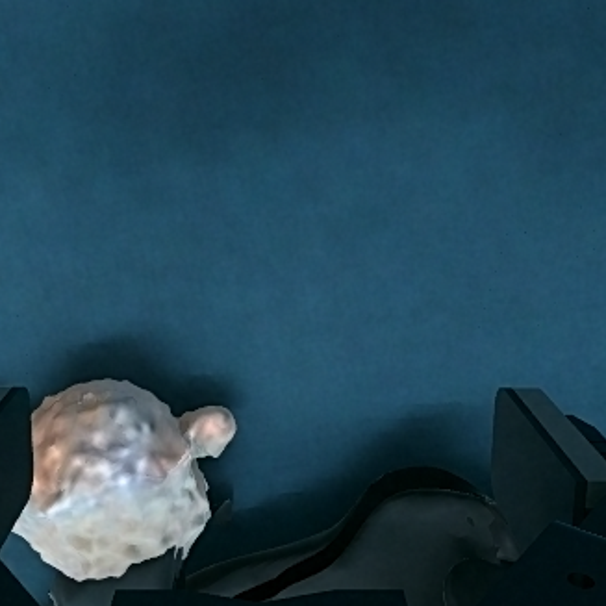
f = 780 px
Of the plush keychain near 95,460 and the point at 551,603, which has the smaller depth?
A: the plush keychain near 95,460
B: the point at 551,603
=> B
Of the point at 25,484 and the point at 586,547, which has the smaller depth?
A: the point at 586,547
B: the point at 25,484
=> A
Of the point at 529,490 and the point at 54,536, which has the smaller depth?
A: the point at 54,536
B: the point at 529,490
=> B
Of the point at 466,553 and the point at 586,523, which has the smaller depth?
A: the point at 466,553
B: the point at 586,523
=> B
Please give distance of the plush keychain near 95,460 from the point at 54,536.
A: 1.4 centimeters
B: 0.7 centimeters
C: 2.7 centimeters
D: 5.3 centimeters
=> C
